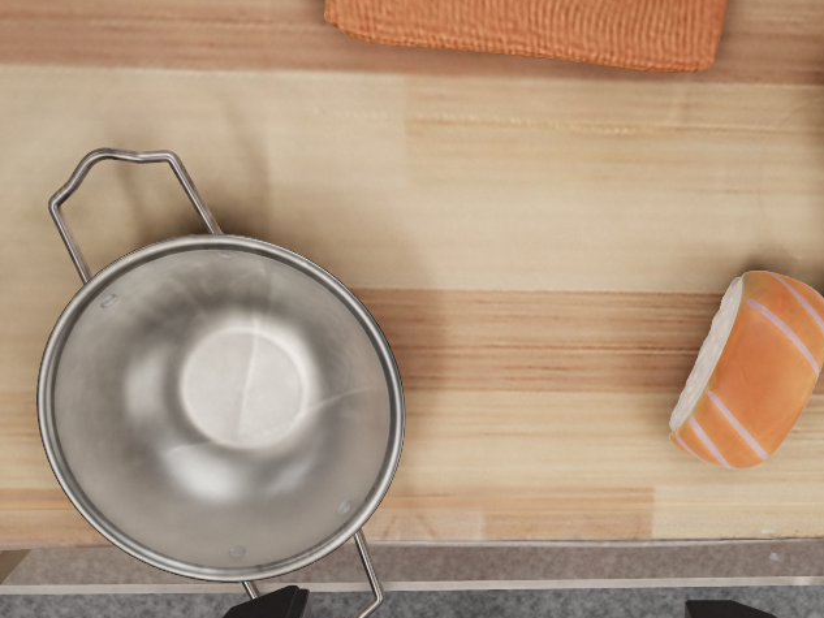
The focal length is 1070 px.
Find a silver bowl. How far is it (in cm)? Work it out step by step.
Location: (271, 398)
Edge pixels: (108, 541), (320, 265)
Size in pixels = √((320 - 108)² + (541 - 265)²) = 348 px
Actual size ≈ 9.6 cm
Distance from the camera = focal length × actual size / size in pixels = 1070 × 9.6 / 348 = 29.5 cm
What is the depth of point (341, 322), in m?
0.296
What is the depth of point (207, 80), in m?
0.289
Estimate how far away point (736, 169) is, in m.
0.306
